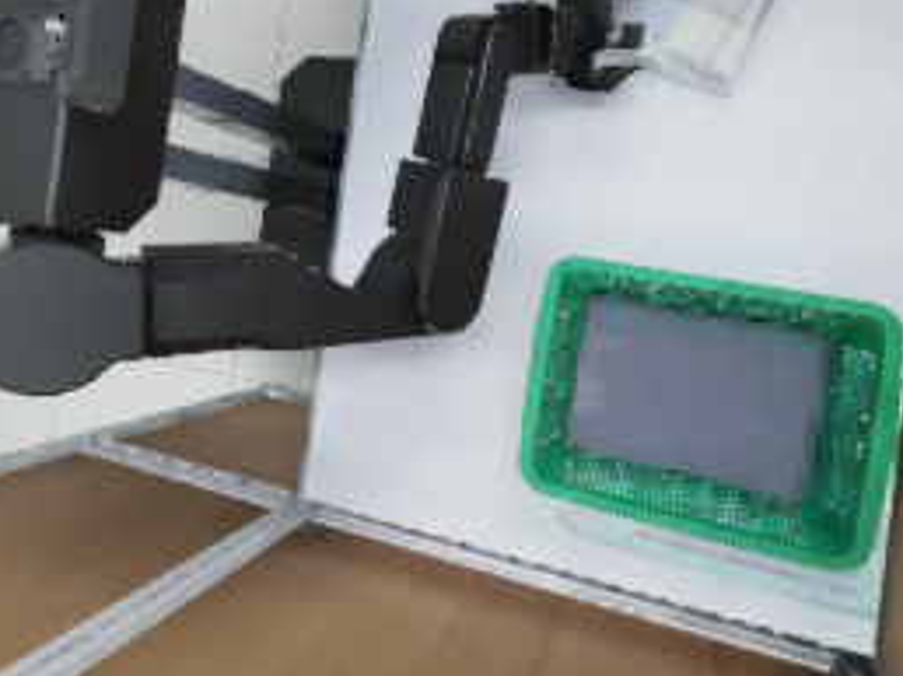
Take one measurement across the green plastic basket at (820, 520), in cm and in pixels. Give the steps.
Real size ≈ 26.8 cm
Edge pixels: (691, 535), (731, 280)
Size in pixels = sqrt((731 - 691)^2 + (535 - 280)^2) = 258 px
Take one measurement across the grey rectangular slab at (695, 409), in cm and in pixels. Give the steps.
Real size ≈ 17.9 cm
Edge pixels: (685, 472), (712, 315)
Size in pixels = sqrt((712 - 685)^2 + (472 - 315)^2) = 159 px
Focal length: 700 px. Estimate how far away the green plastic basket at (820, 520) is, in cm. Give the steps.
Depth = focal length * real size / size in pixels = 700 * 26.8 / 258 = 72.7 cm
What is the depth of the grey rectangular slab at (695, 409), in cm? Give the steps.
Depth = focal length * real size / size in pixels = 700 * 17.9 / 159 = 78.8 cm
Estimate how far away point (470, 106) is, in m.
0.700
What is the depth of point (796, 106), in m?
0.815
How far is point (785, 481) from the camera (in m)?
0.754
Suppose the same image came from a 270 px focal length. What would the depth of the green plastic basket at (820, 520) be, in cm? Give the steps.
Depth = focal length * real size / size in pixels = 270 * 26.8 / 258 = 28.0 cm
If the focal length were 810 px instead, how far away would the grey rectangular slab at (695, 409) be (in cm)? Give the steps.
Depth = focal length * real size / size in pixels = 810 * 17.9 / 159 = 91.2 cm
